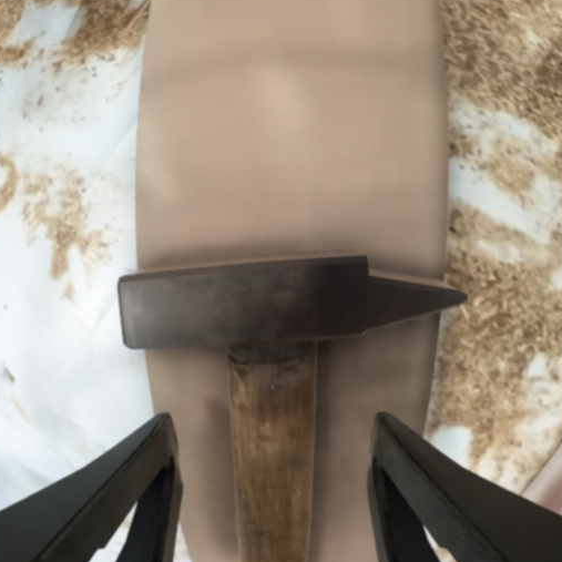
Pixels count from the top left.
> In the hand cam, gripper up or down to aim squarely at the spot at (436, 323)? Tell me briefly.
Up, toward the spot at (436, 323).
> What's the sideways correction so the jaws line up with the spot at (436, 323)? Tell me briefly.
My estimate is 2 inches to the right.
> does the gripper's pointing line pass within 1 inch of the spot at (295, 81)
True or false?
False
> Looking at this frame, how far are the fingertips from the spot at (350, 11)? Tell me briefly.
Estimated at 5 inches.
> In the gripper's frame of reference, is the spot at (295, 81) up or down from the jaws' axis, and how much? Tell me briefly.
Move the gripper 4 inches up.
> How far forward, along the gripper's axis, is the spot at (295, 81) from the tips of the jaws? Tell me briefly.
2 inches along the approach axis.
